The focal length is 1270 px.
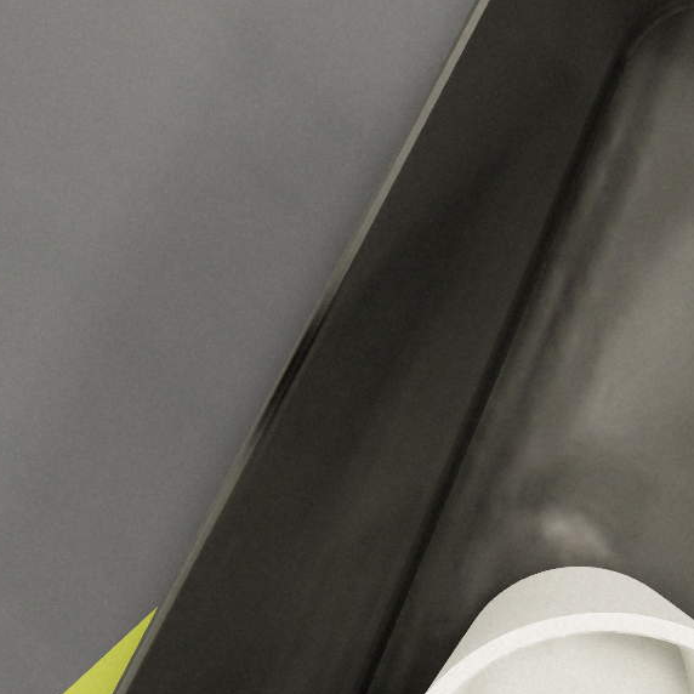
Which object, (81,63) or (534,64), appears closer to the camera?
(534,64)

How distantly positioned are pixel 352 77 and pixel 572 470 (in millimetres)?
45

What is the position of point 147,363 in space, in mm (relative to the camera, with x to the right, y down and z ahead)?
(-20, 2, 132)

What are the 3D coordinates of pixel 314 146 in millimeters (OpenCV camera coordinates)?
(-3, -20, 125)

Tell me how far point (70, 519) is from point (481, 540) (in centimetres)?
4.3

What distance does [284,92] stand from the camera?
0.408 ft

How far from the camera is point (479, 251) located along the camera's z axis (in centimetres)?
11.5

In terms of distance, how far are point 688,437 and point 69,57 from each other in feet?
0.237

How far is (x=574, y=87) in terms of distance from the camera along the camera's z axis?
113 millimetres

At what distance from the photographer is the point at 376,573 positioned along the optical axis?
12.8 centimetres

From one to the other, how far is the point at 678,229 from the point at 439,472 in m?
0.034

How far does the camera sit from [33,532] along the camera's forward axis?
13.7cm

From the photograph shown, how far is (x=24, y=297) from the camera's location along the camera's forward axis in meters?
0.131

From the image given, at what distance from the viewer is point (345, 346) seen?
0.102 metres

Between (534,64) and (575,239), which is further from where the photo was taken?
(575,239)

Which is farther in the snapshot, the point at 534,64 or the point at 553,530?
the point at 553,530

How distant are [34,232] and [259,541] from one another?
42mm

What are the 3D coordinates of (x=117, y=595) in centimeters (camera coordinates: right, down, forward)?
(-2.4, 2.6, 13.8)

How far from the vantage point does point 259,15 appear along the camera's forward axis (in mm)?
123

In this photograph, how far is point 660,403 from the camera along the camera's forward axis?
0.126 meters

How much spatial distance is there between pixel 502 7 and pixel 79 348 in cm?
6.1
